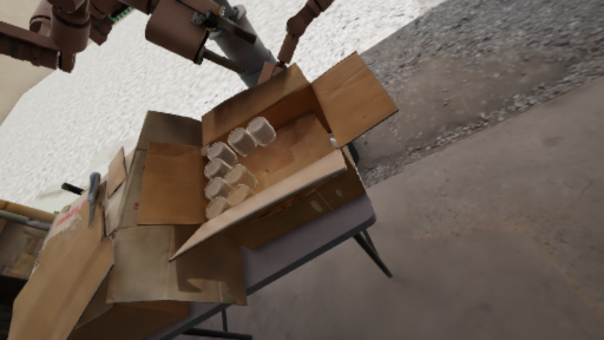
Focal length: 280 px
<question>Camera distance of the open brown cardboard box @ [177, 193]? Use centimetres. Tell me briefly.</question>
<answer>Roughly 65.6 centimeters from the viewpoint.</answer>
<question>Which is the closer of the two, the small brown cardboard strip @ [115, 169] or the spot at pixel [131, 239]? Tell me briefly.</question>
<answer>It's the spot at pixel [131, 239].</answer>
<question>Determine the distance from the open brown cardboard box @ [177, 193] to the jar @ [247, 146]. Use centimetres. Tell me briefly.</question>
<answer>21.4 centimeters or so.</answer>
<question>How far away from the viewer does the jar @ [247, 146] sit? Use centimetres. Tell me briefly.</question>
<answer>Roughly 76.0 centimeters.</answer>
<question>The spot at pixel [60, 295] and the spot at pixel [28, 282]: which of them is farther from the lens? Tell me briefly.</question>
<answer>The spot at pixel [28, 282] is farther.</answer>
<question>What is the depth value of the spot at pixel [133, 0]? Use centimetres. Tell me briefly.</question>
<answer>Depth: 54.3 centimeters.</answer>
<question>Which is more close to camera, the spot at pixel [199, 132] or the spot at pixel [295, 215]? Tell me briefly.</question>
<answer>The spot at pixel [295, 215] is closest.</answer>
